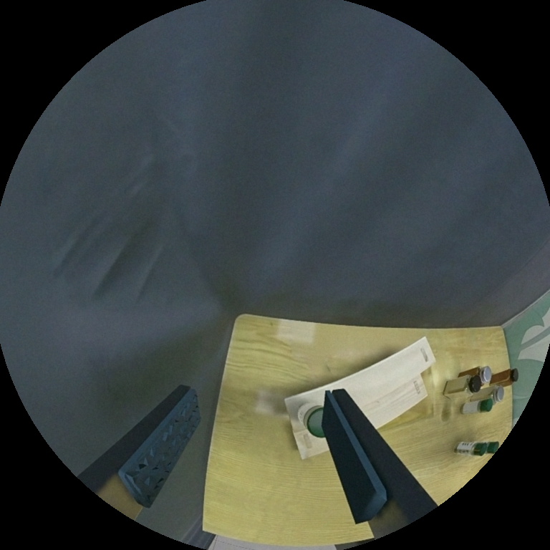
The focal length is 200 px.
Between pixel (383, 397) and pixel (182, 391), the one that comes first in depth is pixel (182, 391).
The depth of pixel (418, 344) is 11.1in.
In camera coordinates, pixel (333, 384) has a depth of 10.2in.
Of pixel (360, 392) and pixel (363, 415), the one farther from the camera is pixel (360, 392).
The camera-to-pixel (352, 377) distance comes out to 10.4in.
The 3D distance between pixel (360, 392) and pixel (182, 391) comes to 11.3in.
